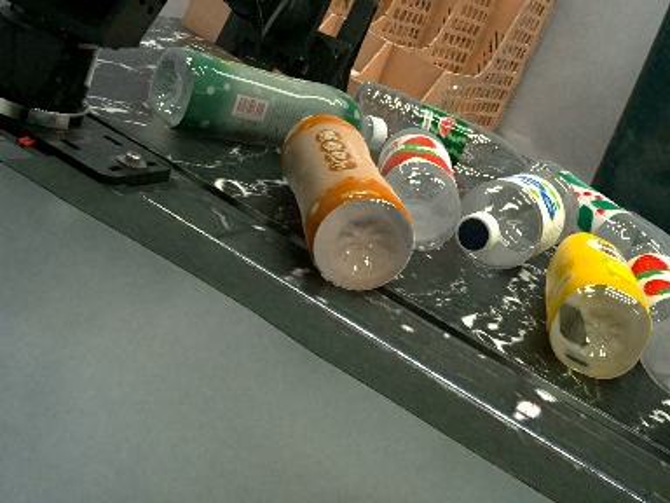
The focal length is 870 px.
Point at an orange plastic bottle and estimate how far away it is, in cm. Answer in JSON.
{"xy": [321, 147], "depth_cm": 61.2}
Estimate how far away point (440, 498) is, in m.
0.39
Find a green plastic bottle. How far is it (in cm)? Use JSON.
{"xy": [229, 96], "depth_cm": 68.5}
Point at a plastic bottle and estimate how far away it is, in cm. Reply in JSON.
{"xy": [541, 206], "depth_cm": 70.2}
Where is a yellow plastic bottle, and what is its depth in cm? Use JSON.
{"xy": [592, 327], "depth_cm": 58.4}
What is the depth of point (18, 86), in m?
0.55
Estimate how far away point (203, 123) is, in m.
0.68
